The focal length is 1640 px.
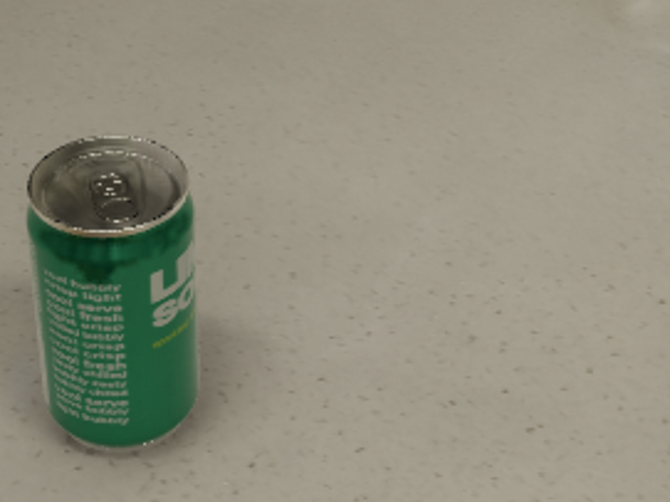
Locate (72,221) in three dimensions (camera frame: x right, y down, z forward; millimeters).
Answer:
(-86, -10, 542)

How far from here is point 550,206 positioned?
2.371 feet

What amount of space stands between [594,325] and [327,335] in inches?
4.23

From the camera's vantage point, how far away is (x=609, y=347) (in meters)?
0.654

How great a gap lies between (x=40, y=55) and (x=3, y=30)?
3.1 cm

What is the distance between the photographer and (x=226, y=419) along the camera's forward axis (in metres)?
0.618

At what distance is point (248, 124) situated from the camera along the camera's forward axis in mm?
764

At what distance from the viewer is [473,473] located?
600 millimetres

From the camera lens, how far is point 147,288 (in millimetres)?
550

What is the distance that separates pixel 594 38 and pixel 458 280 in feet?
0.681

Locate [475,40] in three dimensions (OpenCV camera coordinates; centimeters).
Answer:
(7.1, -10.6, 82.6)

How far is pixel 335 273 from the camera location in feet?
2.244

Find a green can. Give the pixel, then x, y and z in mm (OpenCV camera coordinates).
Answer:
[107,228], at (-75, -7, 540)

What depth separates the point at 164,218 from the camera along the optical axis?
1.773ft
